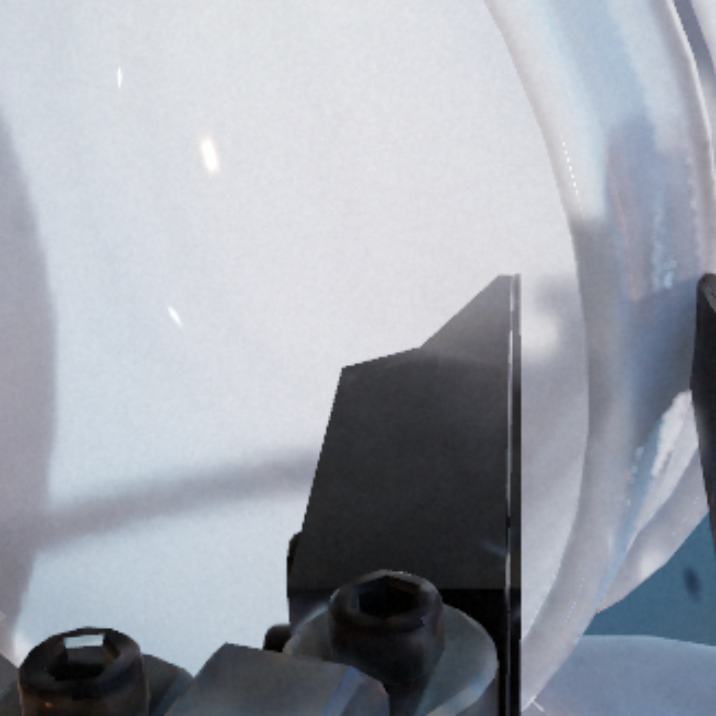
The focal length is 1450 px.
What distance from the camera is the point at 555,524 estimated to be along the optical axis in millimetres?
153

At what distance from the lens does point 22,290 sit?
0.190m

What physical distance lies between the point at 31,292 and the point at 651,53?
10.0 cm

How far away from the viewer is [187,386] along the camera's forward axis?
0.193 m

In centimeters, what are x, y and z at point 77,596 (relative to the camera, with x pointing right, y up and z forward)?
(-3.3, -2.8, 17.6)

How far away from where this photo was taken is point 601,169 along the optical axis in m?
0.102

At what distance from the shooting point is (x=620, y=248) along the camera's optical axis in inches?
4.07

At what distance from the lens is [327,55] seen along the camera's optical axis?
17.3cm

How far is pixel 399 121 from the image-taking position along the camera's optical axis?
17.0cm

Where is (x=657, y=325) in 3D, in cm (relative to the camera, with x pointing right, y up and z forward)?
(2.3, 0.3, 11.0)

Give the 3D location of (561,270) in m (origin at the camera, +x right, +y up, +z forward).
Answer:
(0.023, 0.010, 0.160)

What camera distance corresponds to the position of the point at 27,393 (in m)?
0.188

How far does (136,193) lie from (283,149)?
0.072 ft

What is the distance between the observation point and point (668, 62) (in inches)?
4.71
